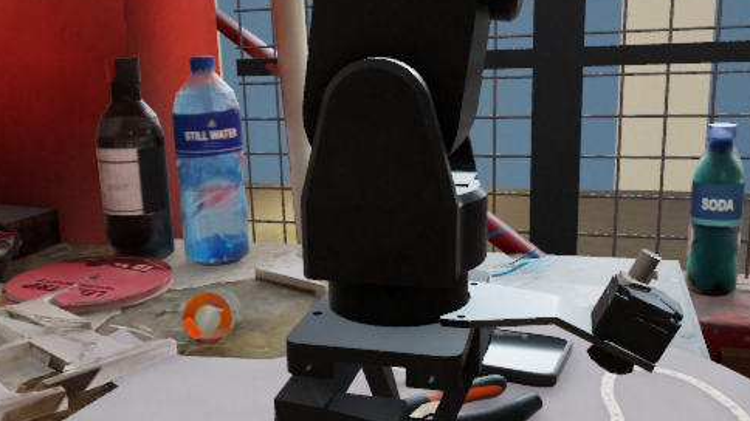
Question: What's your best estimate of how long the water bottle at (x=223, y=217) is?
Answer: ~8.9 inches

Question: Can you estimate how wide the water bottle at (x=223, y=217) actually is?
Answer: ~3.1 inches

